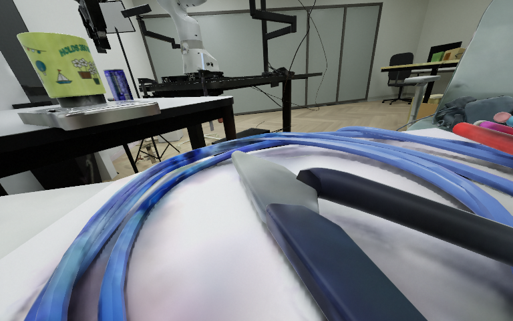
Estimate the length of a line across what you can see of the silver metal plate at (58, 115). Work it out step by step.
Real span ≈ 25.0 cm
Edge pixels: (23, 123), (159, 108)
Span in the image = sqrt((159 - 23)^2 + (123 - 108)^2) = 137 px
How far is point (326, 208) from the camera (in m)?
0.09
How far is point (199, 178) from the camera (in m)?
0.13
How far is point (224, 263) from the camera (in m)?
0.07
